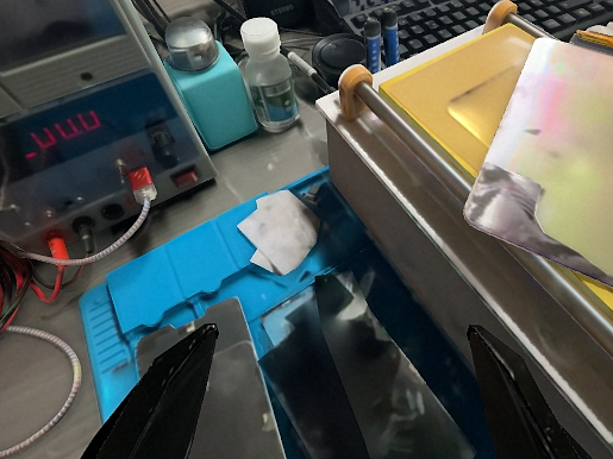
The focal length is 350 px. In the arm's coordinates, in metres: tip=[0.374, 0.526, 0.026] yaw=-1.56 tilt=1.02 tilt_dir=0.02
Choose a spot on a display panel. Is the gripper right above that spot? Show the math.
Display panel: pixel (555, 161)
Spot straight below the gripper: (344, 368)
Offset right in the picture ≈ 0.104 m
Offset up in the picture ≈ 0.081 m
Picture right, in the arm's axes = (cos(yaw), sin(yaw)) = (cos(-1.56), sin(-1.56)) = (0.011, -1.000)
Picture up, in the arm's axes = (-sin(yaw), cos(yaw)) = (1.000, 0.011)
Move = offset right × picture right + offset up × picture up = 0.104 × (0.011, -1.000) + 0.081 × (1.000, 0.011) = (0.082, -0.103) m
Target = tip + move = (0.374, 0.526) + (0.082, -0.103) = (0.456, 0.423) m
Length of the move = √(0.082² + (-0.103)²) = 0.132 m
Lined up (within 0.02 m)? 0.132 ≥ 0.02, so no
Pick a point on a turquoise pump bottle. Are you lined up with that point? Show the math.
Turquoise pump bottle: pixel (216, 96)
Spot straight below the gripper: (344, 368)
Offset right in the picture ≈ -0.107 m
Offset up in the picture ≈ 0.200 m
Picture right, in the arm's axes = (cos(yaw), sin(yaw)) = (cos(-1.56), sin(-1.56)) = (0.011, -1.000)
Picture up, in the arm's axes = (-sin(yaw), cos(yaw)) = (1.000, 0.011)
Move = offset right × picture right + offset up × picture up = -0.107 × (0.011, -1.000) + 0.200 × (1.000, 0.011) = (0.199, 0.109) m
Target = tip + move = (0.374, 0.526) + (0.199, 0.109) = (0.573, 0.635) m
Length of the move = √(0.199² + 0.109²) = 0.227 m
Lined up (within 0.02 m)? 0.227 ≥ 0.02, so no
